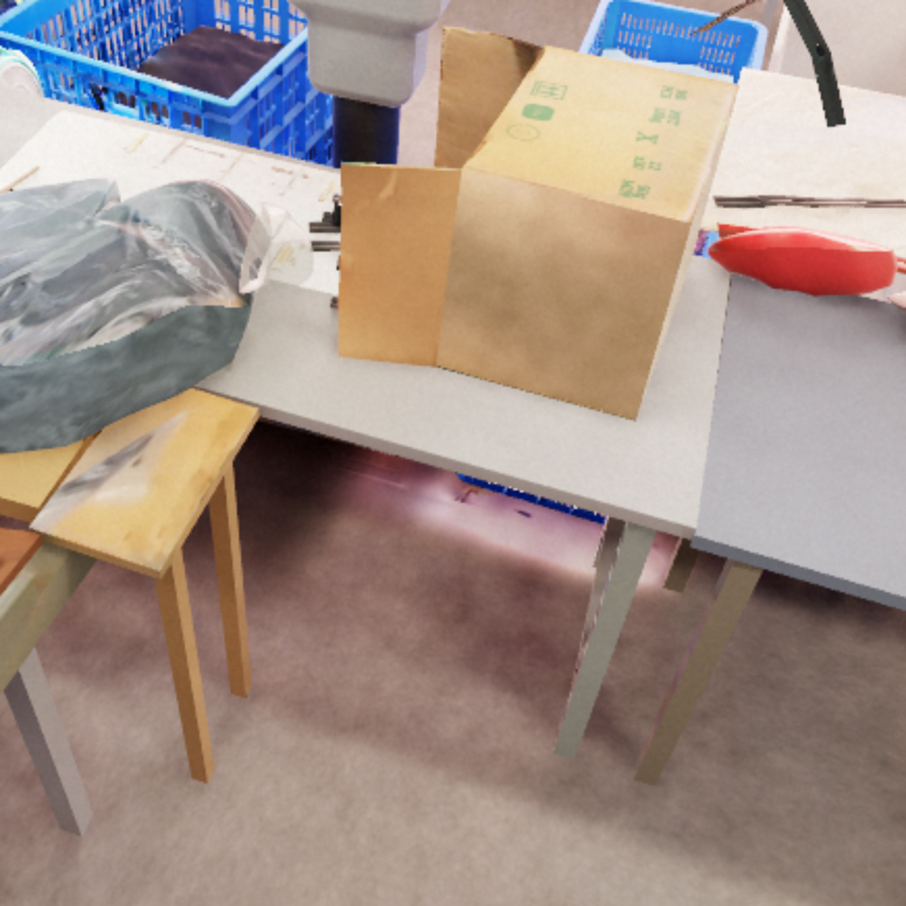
1. Tell me: the blue crate at pixel <647, 9> or the brown cardboard box at pixel <589, 252>, which is nearer the camera?
A: the brown cardboard box
B: the blue crate
A: the brown cardboard box
2. In this image, is the brown cardboard box at pixel <589, 252> narrower than 2 ft?
A: No
B: Yes
B: Yes
3. The small wooden table at pixel <129, 491> vs the blue plastic crate at pixel <202, 9>, which is nearer the lens?
A: the small wooden table
B: the blue plastic crate
A: the small wooden table
4. Next, the distance between the blue plastic crate at pixel <202, 9> and the brown cardboard box at pixel <589, 252>.
A: 8 ft
B: 5 ft
A: 8 ft
